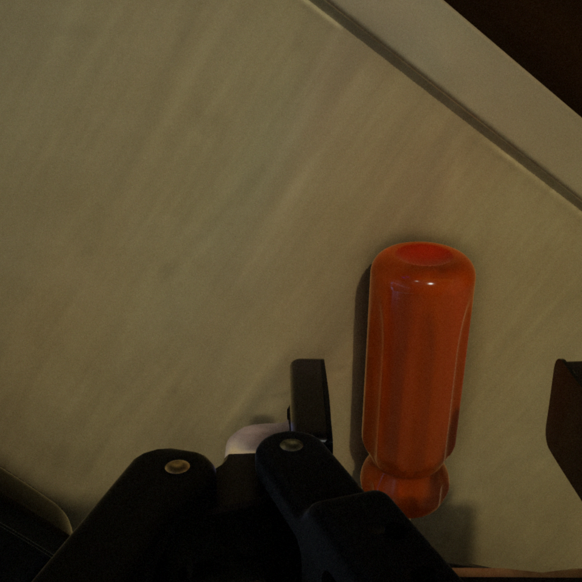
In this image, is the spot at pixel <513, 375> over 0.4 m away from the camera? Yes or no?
No.
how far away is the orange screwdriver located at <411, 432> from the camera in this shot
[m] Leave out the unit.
0.217
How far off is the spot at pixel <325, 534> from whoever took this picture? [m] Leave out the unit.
0.093
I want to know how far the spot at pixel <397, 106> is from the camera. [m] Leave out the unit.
0.204
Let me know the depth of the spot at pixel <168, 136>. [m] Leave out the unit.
0.196
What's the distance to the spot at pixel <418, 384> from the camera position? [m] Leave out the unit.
0.210
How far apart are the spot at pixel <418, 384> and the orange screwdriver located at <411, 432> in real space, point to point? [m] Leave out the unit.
0.017
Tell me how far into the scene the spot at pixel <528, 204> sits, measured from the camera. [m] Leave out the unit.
0.224
